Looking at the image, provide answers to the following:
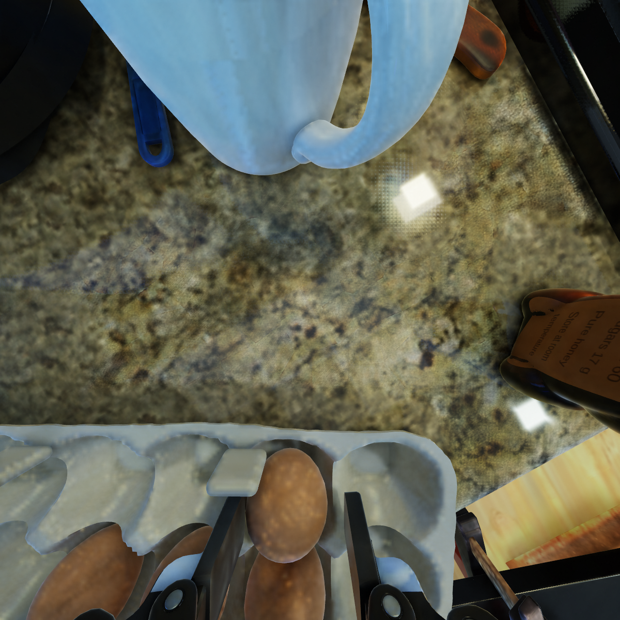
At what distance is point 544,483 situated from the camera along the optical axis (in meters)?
1.041

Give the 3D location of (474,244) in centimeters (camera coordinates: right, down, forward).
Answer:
(9.6, -3.8, 13.8)

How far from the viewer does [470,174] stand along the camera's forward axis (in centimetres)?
13.7

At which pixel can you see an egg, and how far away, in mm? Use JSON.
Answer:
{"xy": [281, 516], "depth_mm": 91}

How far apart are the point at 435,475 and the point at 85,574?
0.521 feet

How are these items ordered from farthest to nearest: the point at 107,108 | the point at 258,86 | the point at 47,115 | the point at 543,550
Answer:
the point at 543,550
the point at 107,108
the point at 47,115
the point at 258,86

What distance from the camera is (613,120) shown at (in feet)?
0.392

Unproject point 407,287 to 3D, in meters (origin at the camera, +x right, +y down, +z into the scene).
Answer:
(0.057, -0.013, 0.138)

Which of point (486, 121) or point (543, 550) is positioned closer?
point (486, 121)

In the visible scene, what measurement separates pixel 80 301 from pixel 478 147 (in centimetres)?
24.6

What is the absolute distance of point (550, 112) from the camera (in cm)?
13.6

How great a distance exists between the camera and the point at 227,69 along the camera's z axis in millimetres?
66

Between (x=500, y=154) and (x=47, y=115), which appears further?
(x=500, y=154)

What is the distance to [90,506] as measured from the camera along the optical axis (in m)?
0.123

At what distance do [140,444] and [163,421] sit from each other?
1.32 inches

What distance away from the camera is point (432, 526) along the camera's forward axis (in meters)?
0.110

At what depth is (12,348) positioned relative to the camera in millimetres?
139

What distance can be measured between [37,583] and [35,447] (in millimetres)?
95
